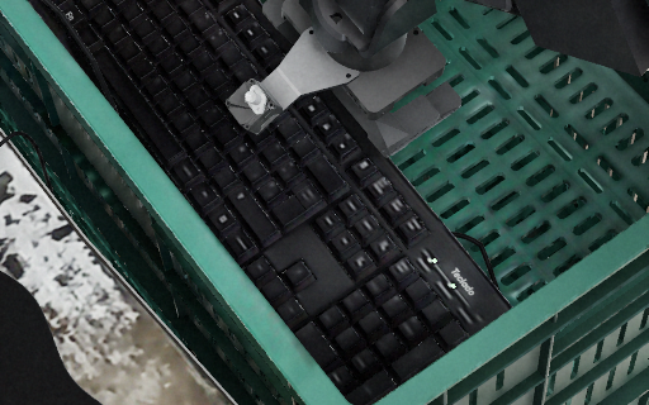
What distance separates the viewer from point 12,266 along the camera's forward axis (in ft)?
3.291

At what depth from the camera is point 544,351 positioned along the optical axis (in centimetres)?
92.9

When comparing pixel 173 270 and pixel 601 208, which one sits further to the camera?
pixel 601 208

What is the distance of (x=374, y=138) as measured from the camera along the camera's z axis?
3.622 feet

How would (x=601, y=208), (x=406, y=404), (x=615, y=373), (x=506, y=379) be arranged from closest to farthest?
1. (x=406, y=404)
2. (x=506, y=379)
3. (x=615, y=373)
4. (x=601, y=208)

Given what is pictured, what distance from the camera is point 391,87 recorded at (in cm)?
109.1

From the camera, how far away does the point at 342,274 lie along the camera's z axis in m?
1.121

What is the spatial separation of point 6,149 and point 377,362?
0.901 feet

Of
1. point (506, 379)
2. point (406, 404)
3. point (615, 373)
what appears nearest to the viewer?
point (406, 404)

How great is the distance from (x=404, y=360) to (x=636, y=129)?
263 mm

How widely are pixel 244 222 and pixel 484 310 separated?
0.589ft

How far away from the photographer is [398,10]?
1005mm

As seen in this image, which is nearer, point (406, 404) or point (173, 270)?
point (406, 404)

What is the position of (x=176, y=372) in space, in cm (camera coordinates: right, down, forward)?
(-8.6, 9.9, 96.2)

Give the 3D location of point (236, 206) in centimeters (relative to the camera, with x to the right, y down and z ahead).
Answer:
(-6.1, 0.3, 115.1)

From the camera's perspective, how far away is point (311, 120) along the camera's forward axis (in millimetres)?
1174

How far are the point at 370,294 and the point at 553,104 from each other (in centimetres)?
22.0

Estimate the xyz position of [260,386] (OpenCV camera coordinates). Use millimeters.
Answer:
(-39, 114, 1024)

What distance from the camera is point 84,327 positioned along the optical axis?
3.216 ft

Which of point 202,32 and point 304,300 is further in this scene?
point 202,32

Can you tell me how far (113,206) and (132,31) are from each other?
190 mm

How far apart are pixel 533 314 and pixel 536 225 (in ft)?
0.999

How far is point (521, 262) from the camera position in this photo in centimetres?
115.1
